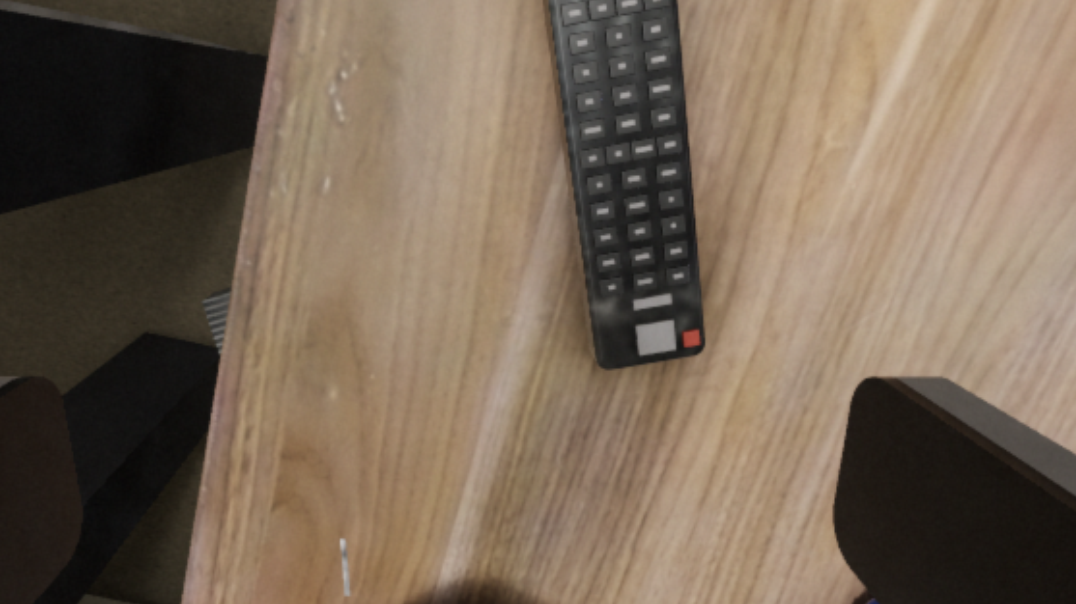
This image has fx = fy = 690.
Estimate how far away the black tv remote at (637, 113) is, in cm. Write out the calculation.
Physical span ≈ 4.2 cm
Opposite edges: (558, 120), (685, 110)
Span in the image = sqrt((685 - 558)^2 + (120 - 110)^2) = 127 px
Distance from the camera = focal length * physical span / span in the image = 690 * 4.2 / 127 = 22.8 cm
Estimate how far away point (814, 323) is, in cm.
27.4
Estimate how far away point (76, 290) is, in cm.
118.7
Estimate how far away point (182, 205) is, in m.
1.15
